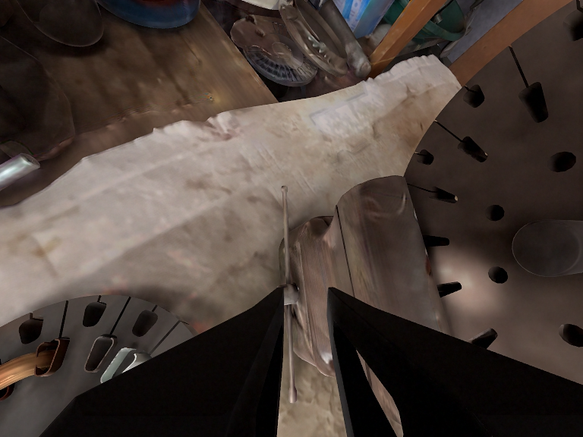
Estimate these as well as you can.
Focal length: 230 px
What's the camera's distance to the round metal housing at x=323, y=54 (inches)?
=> 15.6 inches
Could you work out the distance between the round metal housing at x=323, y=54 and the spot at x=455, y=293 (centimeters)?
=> 43.4 centimeters
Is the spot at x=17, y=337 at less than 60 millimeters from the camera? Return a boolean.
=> false
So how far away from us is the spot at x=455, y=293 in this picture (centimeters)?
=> 10.0 centimeters
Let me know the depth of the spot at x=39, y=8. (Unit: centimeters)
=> 23.4 centimeters
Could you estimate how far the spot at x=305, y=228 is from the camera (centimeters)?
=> 17.7 centimeters
